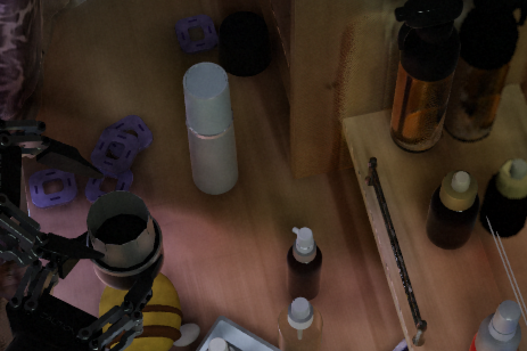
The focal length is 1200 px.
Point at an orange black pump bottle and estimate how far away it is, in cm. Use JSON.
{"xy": [433, 37], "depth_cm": 98.4}
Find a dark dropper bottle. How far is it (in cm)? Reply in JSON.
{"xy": [459, 228], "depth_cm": 104.4}
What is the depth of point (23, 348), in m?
0.933
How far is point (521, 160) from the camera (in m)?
0.923
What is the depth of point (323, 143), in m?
1.184
